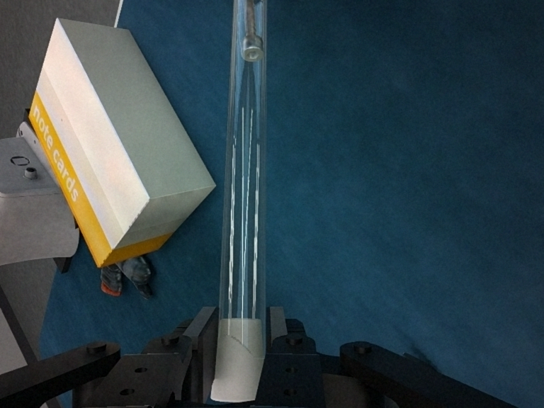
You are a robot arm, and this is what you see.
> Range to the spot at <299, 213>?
That's 29.0 centimeters.
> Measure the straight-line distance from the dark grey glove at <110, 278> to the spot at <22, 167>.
Best guess: 21.5 centimeters.
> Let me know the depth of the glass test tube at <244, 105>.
Roughly 17.0 centimeters.
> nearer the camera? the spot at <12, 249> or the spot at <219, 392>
Should be the spot at <219, 392>.
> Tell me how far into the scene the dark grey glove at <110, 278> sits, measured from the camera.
Around 48.2 centimeters.
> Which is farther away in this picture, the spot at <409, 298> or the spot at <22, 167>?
I think the spot at <22, 167>.
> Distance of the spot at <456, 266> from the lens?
The spot at <456, 266> sits about 22.3 centimeters away.
